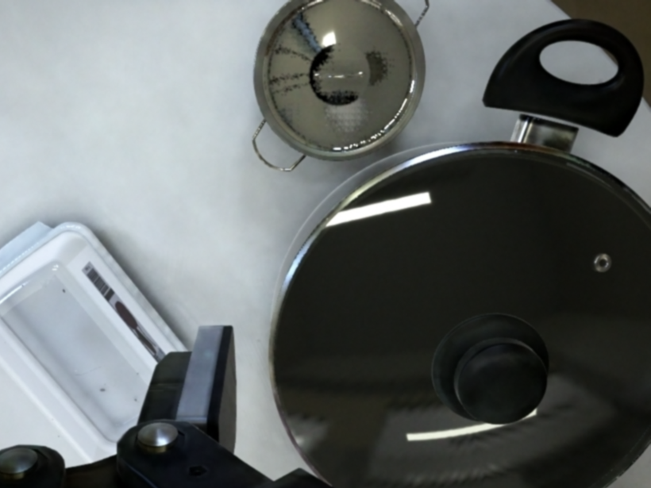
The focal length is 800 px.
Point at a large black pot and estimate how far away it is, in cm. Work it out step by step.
Location: (517, 68)
Edge pixels: (503, 54), (643, 88)
Span in pixels = √((643 - 503)² + (88 - 54)²) = 144 px
Actual span ≈ 7.7 cm
Depth = focal length · actual span / span in pixels = 800 · 7.7 / 144 = 42.8 cm
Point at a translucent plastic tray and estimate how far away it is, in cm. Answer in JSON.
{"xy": [6, 263], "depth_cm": 55.0}
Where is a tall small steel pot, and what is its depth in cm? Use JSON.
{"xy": [420, 86], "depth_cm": 46.5}
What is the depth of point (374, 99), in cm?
46.9
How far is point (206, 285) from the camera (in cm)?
57.3
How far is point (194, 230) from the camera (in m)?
0.561
